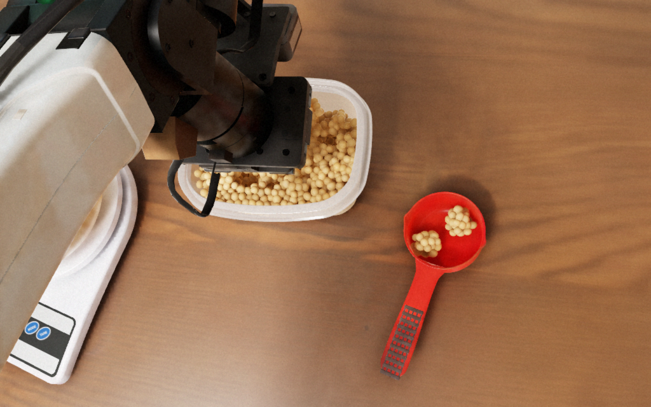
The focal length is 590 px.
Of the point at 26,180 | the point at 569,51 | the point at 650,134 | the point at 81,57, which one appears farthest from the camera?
the point at 569,51

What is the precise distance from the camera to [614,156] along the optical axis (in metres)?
0.488

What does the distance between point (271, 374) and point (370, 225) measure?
154 millimetres

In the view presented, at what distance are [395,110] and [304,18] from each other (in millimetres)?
146

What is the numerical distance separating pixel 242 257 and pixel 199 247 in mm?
45

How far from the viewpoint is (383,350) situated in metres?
0.487

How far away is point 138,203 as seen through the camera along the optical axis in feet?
1.926

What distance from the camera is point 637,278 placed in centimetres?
45.6

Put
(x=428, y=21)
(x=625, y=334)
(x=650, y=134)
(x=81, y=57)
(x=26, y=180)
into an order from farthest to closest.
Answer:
(x=428, y=21) > (x=650, y=134) > (x=625, y=334) > (x=81, y=57) > (x=26, y=180)

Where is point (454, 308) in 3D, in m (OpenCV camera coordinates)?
(0.105, 0.086, 0.483)

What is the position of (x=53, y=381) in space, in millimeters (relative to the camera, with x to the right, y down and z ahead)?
(-246, 161, 535)

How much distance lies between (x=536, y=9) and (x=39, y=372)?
56.4cm

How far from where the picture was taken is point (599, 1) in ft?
1.746

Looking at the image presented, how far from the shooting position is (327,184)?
486 mm

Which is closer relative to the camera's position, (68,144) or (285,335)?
(68,144)

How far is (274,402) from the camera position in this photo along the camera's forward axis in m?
0.496

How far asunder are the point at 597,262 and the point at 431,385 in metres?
0.164

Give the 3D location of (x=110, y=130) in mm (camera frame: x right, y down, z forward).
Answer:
(-87, -30, 241)

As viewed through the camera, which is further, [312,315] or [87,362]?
[87,362]

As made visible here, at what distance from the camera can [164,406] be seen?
1.700ft

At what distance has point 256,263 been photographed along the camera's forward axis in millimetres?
537

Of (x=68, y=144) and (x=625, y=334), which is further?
(x=625, y=334)

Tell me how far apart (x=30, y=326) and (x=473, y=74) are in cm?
47.1
